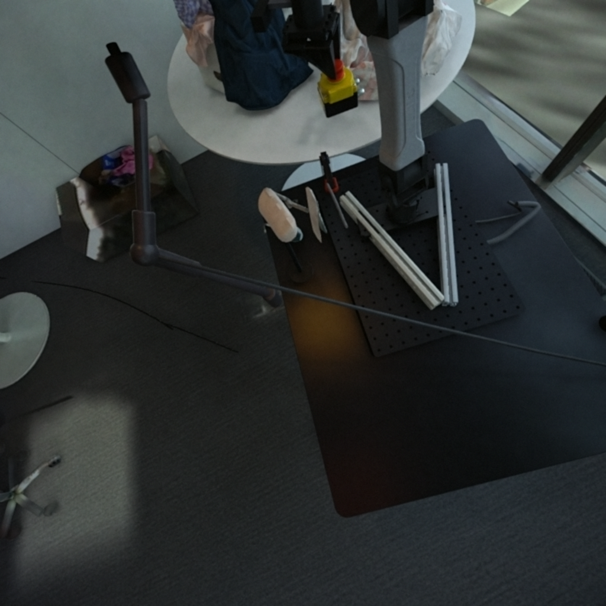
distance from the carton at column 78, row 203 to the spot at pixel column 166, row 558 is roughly 196.0 centimetres
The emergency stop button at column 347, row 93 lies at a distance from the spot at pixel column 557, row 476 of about 155.0 centimetres.
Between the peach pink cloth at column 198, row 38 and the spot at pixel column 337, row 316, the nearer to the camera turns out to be the spot at pixel column 337, row 316.
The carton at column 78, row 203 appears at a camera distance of 174.3 centimetres.
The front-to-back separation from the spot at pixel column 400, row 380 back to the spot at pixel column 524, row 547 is 52.0 centimetres.
